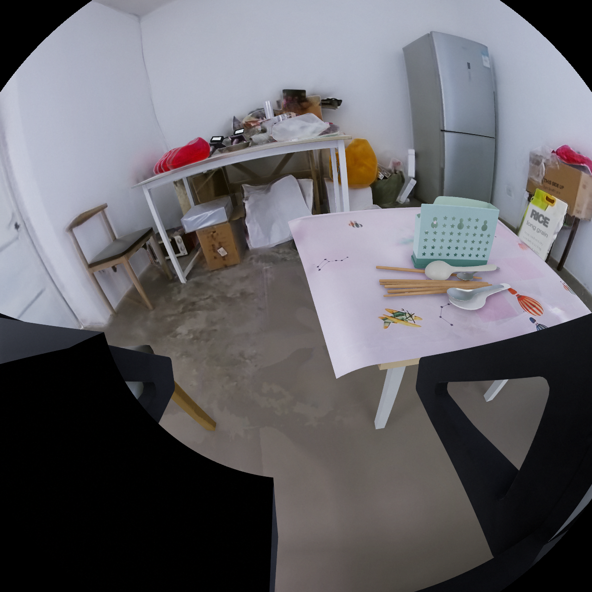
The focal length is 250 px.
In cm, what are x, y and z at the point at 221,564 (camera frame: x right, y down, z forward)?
(-0.6, 2.2, 1.1)

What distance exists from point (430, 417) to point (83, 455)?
9.6 cm

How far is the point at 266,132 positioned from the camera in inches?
50.29

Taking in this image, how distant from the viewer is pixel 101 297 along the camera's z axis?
1.30 metres

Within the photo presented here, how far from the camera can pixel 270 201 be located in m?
1.64

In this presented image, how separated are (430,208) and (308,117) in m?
0.97

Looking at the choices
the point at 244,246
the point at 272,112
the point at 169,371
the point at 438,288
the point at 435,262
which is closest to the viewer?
the point at 169,371

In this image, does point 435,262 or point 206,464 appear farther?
point 435,262

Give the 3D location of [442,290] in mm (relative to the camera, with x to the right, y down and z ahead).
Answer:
(281, -10, 418)

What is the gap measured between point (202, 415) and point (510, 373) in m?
0.81

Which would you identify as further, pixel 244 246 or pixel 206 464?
pixel 244 246

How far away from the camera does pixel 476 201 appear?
0.42 meters

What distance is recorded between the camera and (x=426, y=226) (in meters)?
0.44

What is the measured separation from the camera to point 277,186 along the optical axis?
164.3 centimetres

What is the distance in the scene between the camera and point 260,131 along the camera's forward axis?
1295mm

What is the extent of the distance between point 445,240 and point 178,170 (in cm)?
124.8

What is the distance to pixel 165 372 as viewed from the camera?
83 mm
